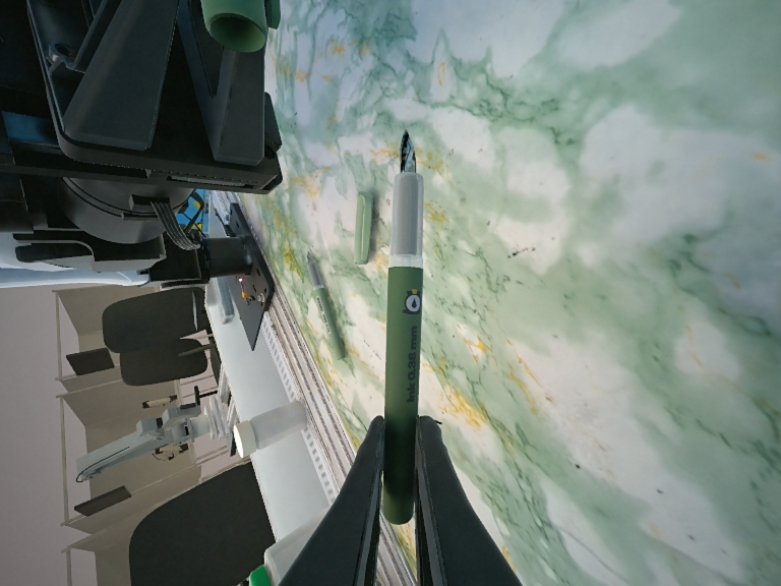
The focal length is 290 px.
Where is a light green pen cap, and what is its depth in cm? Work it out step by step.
Pixel: (359, 241)
Endpoints: (360, 264), (365, 191)
Size in pixels = √((365 - 360)² + (264 - 191)²) = 73 px
True size ≈ 5.9 cm
Distance = focal length · true size / size in pixels = 290 · 5.9 / 73 = 23.4 cm
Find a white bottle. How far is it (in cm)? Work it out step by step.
Pixel: (266, 427)
Endpoints: (272, 409), (284, 438)
Size in pixels = √((284 - 272)² + (438 - 409)²) = 31 px
True size ≈ 4.2 cm
Distance = focal length · true size / size in pixels = 290 · 4.2 / 31 = 39.3 cm
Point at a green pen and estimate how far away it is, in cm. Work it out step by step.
Pixel: (336, 341)
Endpoints: (307, 250), (341, 358)
Size in pixels = √((341 - 307)² + (358 - 250)²) = 113 px
True size ≈ 12.6 cm
Distance = focal length · true size / size in pixels = 290 · 12.6 / 113 = 32.3 cm
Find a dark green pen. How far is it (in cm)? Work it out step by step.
Pixel: (399, 387)
Endpoints: (398, 524), (409, 136)
Size in pixels = √((409 - 398)² + (524 - 136)²) = 388 px
True size ≈ 12.1 cm
Distance = focal length · true size / size in pixels = 290 · 12.1 / 388 = 9.0 cm
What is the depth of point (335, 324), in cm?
31.4
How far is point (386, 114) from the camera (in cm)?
21.4
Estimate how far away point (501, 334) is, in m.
0.170
